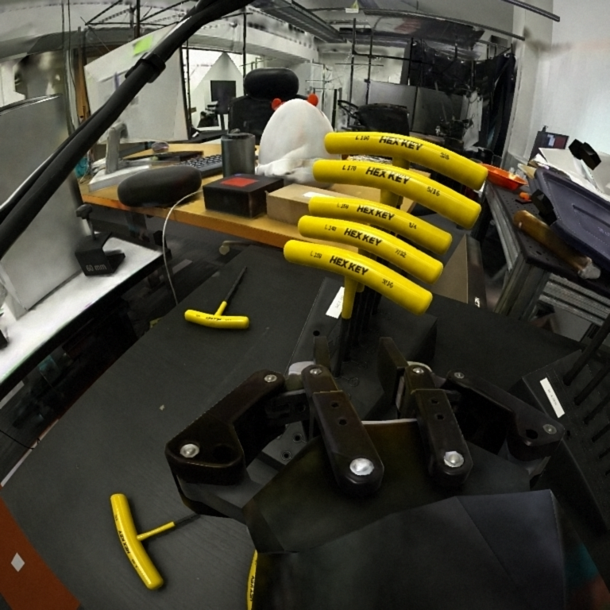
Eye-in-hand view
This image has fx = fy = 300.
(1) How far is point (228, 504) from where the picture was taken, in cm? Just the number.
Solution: 7
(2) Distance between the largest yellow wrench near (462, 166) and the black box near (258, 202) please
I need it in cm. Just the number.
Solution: 40
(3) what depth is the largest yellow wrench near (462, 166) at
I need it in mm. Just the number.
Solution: 169
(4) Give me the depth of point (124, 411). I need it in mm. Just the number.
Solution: 234
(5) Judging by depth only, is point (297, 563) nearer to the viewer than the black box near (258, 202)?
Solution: yes
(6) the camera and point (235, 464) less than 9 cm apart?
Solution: yes
